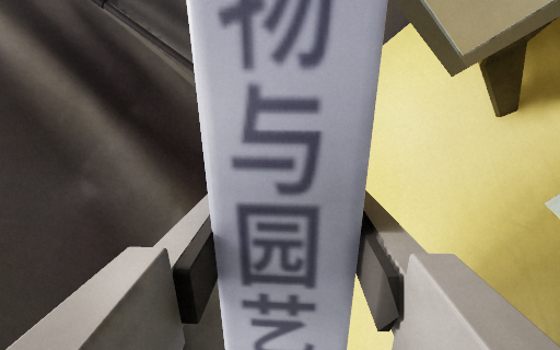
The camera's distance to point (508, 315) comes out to 2.5 cm.
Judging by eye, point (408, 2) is 21.6 cm from the camera.
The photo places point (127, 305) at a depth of 2.8 cm.
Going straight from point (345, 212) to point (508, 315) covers 2.6 cm.
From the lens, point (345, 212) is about 4.6 cm away.
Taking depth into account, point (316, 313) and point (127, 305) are 4.2 cm apart.
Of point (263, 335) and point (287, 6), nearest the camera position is point (287, 6).
